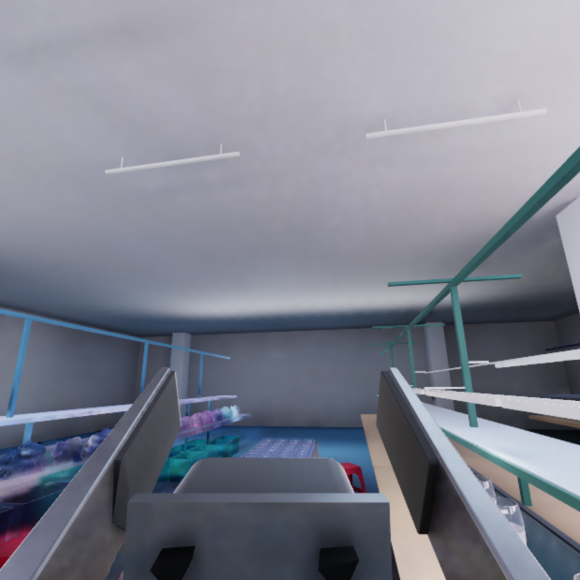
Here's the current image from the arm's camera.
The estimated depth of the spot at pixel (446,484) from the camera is 9.2 centimeters.
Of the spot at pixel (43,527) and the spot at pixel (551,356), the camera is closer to the spot at pixel (43,527).
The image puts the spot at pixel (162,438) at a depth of 12.8 centimeters.
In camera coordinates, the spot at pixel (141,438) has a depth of 10.9 centimeters.
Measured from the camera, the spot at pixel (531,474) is 103.8 centimeters away.
